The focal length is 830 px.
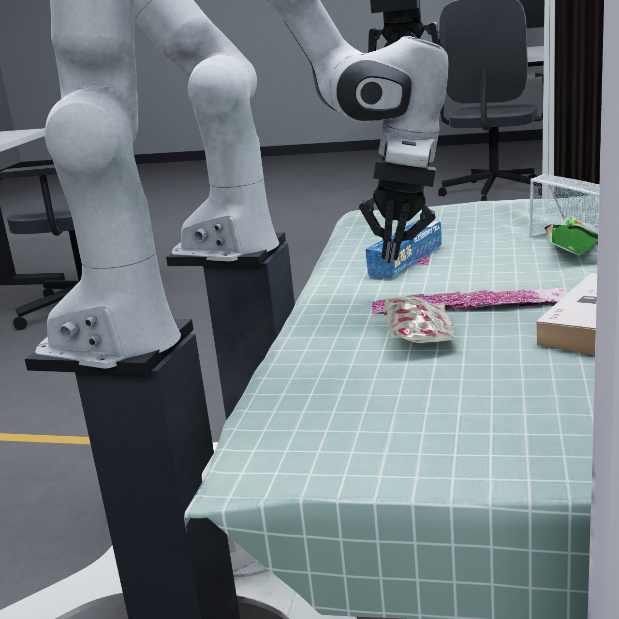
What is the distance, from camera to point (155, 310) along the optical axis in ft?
4.090

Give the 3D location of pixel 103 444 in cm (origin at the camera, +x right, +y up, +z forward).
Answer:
(-32.2, -21.1, 130.3)

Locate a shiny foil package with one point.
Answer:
(409, 323)

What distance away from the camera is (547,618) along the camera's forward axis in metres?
0.875

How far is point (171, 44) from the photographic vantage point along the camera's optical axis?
61.58 inches

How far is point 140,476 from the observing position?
1306 mm

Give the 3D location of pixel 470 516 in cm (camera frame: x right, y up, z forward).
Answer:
(16.2, -20.8, 83.9)

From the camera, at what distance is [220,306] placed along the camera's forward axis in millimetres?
1734

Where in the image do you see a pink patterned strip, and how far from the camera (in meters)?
[476, 302], 1.323 meters

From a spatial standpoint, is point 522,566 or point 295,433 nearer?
point 522,566

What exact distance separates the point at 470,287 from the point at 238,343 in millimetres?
554

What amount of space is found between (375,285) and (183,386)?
15.40 inches

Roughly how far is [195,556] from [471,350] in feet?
1.862

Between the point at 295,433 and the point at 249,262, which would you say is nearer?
the point at 295,433

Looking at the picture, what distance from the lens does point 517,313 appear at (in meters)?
1.289

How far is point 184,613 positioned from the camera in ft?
4.559

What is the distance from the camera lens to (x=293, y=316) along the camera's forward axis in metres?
1.366

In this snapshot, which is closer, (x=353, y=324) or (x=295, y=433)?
(x=295, y=433)

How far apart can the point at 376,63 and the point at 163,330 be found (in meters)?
0.505

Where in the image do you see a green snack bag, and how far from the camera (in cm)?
(574, 231), 145.0 cm
